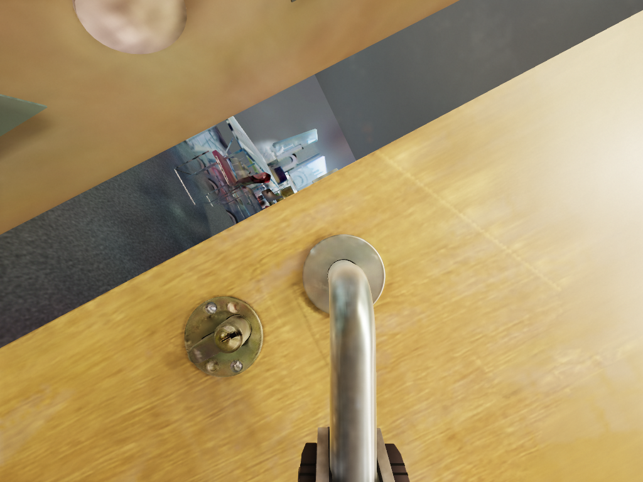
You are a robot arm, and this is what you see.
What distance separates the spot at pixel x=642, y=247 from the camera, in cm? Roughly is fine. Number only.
15
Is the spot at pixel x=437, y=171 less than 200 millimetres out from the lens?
yes
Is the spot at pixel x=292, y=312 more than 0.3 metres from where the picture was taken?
no
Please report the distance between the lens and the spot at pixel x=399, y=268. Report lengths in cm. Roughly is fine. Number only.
15
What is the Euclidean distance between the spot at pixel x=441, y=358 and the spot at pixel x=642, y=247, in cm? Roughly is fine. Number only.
14
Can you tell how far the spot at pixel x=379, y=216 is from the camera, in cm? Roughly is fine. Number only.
15
